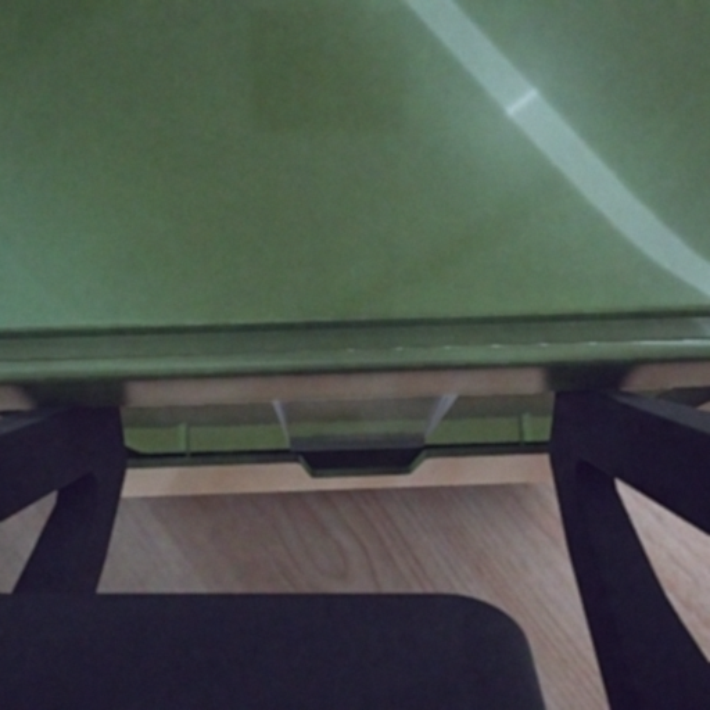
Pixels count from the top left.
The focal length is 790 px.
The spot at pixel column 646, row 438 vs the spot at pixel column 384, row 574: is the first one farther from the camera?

No

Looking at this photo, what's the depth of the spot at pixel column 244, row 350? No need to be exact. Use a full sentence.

The picture puts the spot at pixel column 244, row 350 at a depth of 4 inches.

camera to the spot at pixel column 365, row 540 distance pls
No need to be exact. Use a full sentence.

The estimated depth of the spot at pixel column 365, row 540 from the camera is 10 inches.

